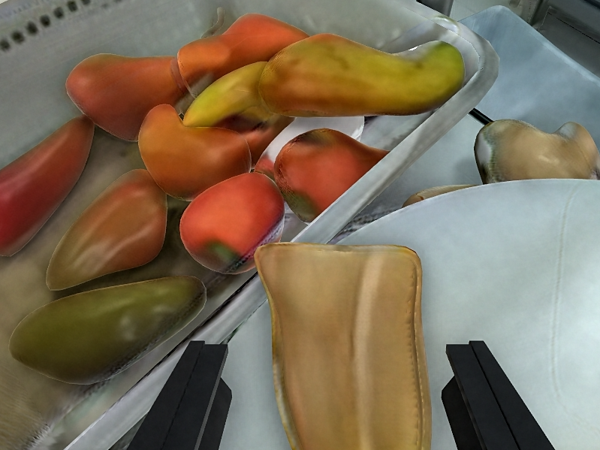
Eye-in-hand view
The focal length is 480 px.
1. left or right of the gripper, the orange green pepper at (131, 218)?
From what I can see, left.
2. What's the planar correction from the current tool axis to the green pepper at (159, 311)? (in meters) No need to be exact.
The in-plane displacement from the gripper axis to the green pepper at (159, 311) amounts to 0.10 m left and 0.04 m down.
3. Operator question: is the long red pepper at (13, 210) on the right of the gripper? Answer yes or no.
No.
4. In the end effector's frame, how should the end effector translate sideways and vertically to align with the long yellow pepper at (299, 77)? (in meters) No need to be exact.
The alignment correction needed for the long yellow pepper at (299, 77) in the gripper's frame is 0.02 m left and 0.08 m up.
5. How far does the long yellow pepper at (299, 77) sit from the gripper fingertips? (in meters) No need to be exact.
Estimated at 0.18 m.
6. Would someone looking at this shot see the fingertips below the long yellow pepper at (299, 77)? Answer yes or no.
Yes.
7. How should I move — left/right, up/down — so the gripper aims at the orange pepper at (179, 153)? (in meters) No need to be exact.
Adjust 0.10 m left and 0.03 m up.
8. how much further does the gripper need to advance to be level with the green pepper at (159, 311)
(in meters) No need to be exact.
Estimated 0.09 m.
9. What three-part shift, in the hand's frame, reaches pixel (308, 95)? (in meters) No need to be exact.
Estimate: 0.01 m left, 0.07 m up and 0.16 m forward.
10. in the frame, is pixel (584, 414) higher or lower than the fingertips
Pixel (584, 414) is lower in the frame.
